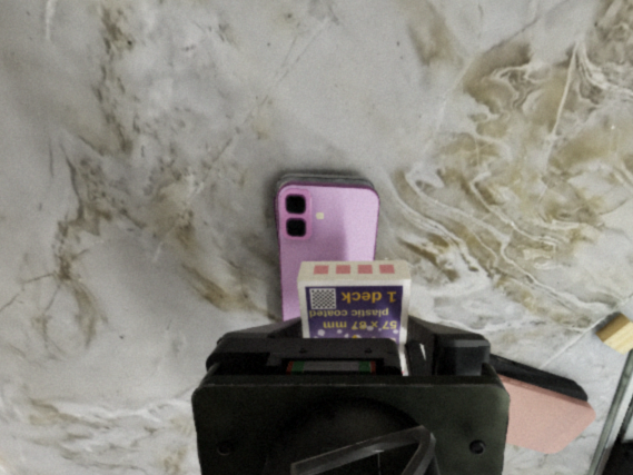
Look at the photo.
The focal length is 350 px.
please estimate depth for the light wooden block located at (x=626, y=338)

0.285 m.

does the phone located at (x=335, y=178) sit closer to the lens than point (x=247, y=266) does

Yes.

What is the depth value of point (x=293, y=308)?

0.287 m.

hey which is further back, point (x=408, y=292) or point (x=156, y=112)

Point (x=156, y=112).

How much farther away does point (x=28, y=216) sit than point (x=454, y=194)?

0.045 m.

